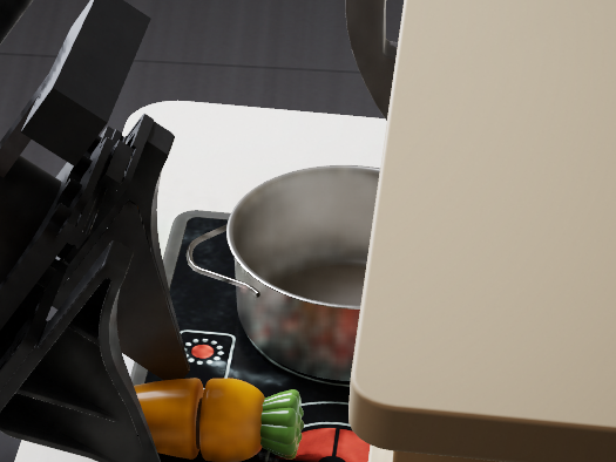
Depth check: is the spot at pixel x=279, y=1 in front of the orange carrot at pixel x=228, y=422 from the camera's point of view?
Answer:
No.
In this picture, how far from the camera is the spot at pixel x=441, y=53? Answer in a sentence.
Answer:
The spot at pixel x=441, y=53 sits about 0.51 m away.
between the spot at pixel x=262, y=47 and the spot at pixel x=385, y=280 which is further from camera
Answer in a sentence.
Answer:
I think the spot at pixel x=262, y=47.
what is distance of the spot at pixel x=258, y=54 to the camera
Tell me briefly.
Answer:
Approximately 2.42 m.
